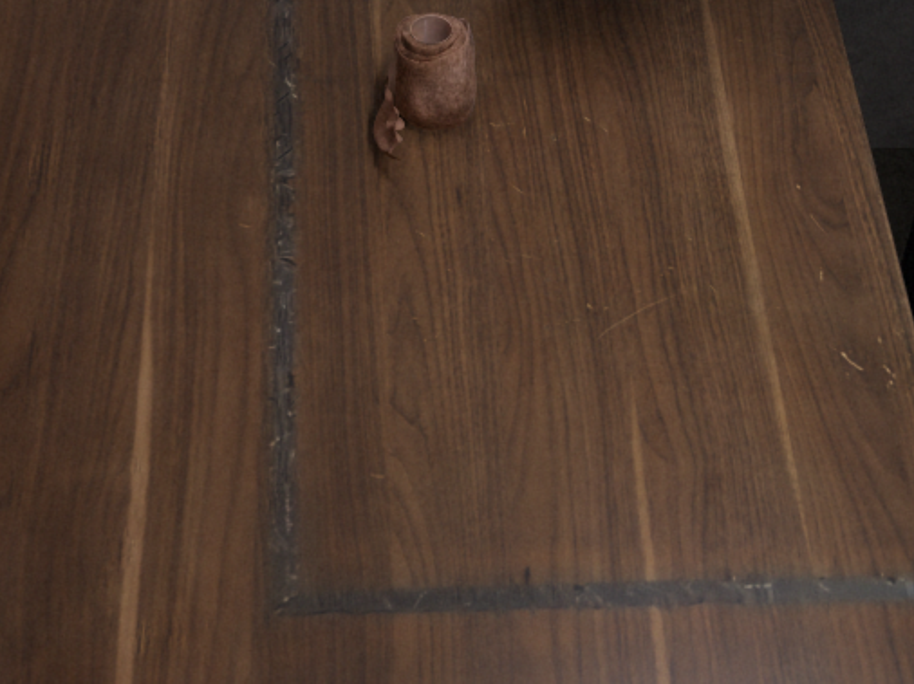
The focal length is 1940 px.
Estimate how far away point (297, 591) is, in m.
1.275
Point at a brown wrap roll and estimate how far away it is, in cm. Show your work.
Pixel: (439, 74)
Edge pixels: (386, 79), (474, 99)
Span in pixels = √((474 - 386)² + (99 - 79)²) = 90 px
True span ≈ 7.3 cm
Depth = focal length · true span / span in pixels = 1940 · 7.3 / 90 = 157.4 cm
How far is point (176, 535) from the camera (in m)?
1.299
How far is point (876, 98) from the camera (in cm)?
270.8
